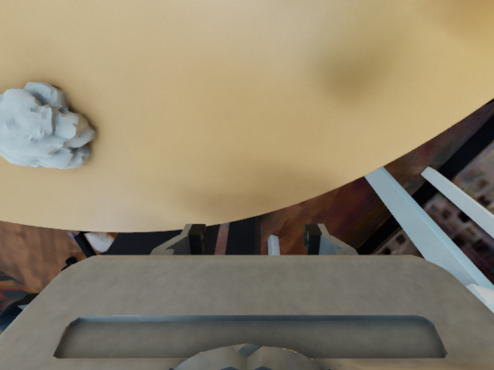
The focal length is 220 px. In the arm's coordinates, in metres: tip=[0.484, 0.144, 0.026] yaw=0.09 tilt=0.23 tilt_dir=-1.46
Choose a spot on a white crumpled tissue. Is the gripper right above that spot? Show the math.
White crumpled tissue: at (49, 139)
Going straight down, the gripper lands at: (255, 177)
Error right in the image ~ -0.170 m
Error up in the image ~ 0.059 m
Image right, in the arm's axes = (cos(yaw), sin(yaw)) = (cos(0.09), sin(0.09)) = (0.996, 0.090)
Image up, in the arm's axes = (-sin(yaw), cos(yaw)) = (-0.090, 0.996)
Move = error right * image right + error up * image up = -0.170 * (0.996, 0.090) + 0.059 * (-0.090, 0.996) = (-0.175, 0.043) m
Goal = tip + move = (0.484, 0.144) + (-0.175, 0.043) = (0.309, 0.187) m
Length of the move = sqrt((-0.175)**2 + 0.043**2) = 0.180 m
Lined up (within 0.02 m)? 0.180 >= 0.02, so no
